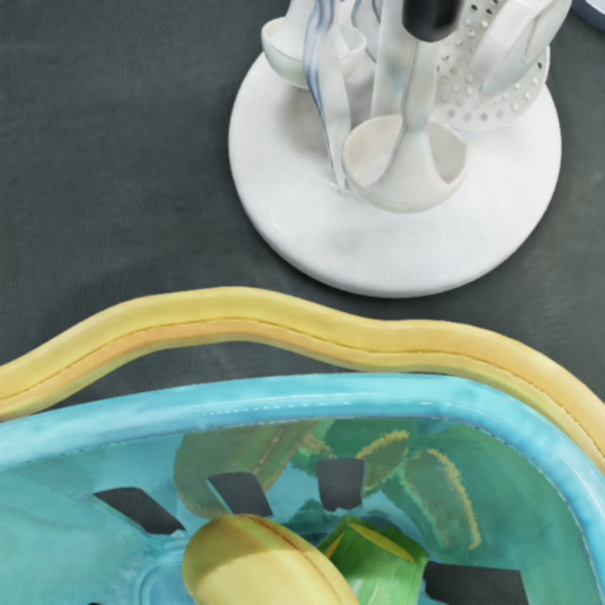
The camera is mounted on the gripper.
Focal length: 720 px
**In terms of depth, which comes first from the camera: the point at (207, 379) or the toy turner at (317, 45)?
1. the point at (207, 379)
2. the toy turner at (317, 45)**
2

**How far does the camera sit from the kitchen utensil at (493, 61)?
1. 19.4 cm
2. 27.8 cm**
1

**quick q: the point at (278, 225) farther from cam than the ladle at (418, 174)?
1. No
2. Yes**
2

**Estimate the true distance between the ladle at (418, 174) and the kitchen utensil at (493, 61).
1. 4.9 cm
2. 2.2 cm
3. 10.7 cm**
1

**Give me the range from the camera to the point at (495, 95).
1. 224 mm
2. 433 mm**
1

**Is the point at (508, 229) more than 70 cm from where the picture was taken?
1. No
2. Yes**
1

